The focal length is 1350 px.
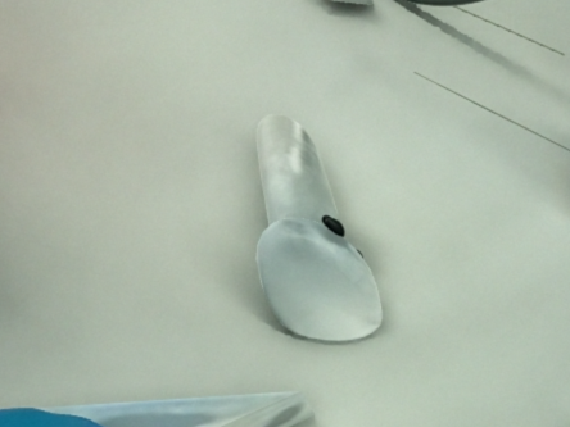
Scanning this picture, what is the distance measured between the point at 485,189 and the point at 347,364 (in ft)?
0.463

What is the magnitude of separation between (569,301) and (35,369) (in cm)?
27.5

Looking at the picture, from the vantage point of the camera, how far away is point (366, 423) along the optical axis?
2.139ft

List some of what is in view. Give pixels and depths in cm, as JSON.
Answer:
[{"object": "white game controller", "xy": [295, 284], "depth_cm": 67.3}]

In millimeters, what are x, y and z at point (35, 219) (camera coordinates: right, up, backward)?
(-140, -4, -755)

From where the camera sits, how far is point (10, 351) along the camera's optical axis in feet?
2.274

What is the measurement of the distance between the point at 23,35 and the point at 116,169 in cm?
14.3

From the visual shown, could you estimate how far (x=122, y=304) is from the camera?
2.330ft

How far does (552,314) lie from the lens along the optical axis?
2.263 ft

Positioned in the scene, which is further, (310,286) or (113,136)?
(113,136)

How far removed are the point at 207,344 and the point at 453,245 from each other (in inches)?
5.65

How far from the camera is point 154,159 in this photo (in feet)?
2.563

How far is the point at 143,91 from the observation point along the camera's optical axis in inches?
32.32

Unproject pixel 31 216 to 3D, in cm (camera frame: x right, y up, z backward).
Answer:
(-14.3, -0.1, -75.7)

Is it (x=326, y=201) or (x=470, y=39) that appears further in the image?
(x=470, y=39)

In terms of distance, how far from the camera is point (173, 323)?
2.295ft

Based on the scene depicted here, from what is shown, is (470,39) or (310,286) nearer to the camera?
(310,286)

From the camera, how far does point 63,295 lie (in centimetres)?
71.7
